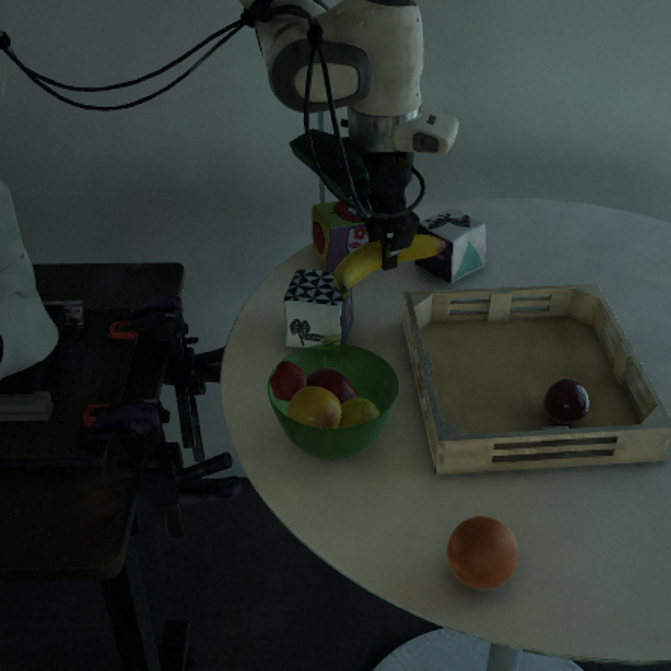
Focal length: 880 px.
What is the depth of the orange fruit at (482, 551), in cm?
84.4
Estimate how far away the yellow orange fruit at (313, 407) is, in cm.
97.8
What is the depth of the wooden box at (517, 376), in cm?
111.2
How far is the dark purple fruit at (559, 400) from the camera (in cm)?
105.6
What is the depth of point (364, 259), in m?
1.144
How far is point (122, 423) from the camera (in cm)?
105.0
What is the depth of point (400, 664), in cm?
199.3
